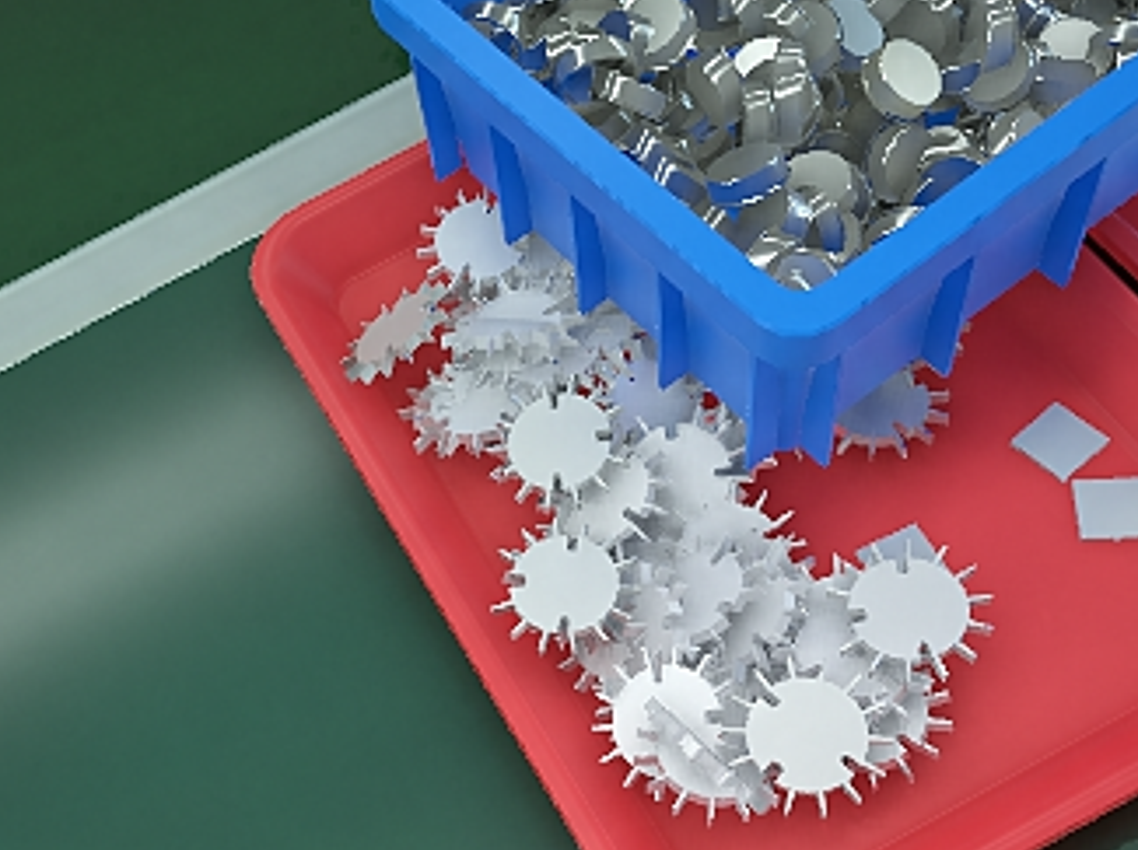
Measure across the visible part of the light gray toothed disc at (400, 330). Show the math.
True size ≈ 4.7 cm
Endpoints: (347, 375), (448, 291)
Size in pixels = √((448 − 347)² + (375 − 291)²) = 131 px
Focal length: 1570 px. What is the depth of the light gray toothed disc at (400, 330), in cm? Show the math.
Depth = focal length × true size / size in pixels = 1570 × 4.7 / 131 = 56.3 cm
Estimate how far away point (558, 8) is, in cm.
52.6
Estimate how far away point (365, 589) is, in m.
0.542
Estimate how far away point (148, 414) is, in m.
0.597
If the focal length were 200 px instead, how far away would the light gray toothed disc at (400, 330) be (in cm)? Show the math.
Depth = focal length × true size / size in pixels = 200 × 4.7 / 131 = 7.2 cm
